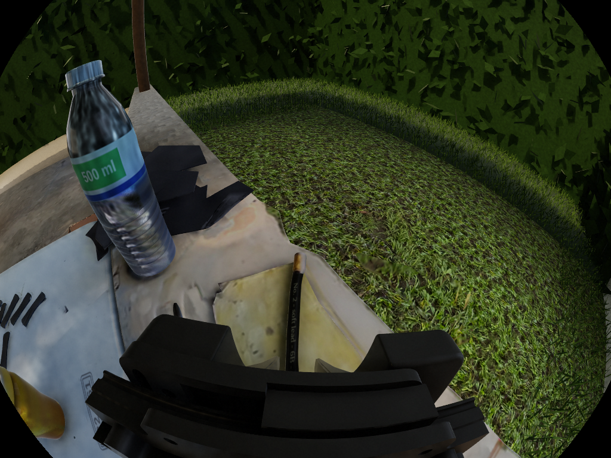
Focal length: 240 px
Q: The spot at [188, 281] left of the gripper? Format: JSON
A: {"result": true}
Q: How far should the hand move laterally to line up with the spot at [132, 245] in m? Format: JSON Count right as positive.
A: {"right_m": -0.150}
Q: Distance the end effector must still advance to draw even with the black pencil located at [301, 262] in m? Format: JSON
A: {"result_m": 0.087}
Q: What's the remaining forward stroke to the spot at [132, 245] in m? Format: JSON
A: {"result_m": 0.050}
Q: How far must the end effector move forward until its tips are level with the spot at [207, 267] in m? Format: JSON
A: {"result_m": 0.094}
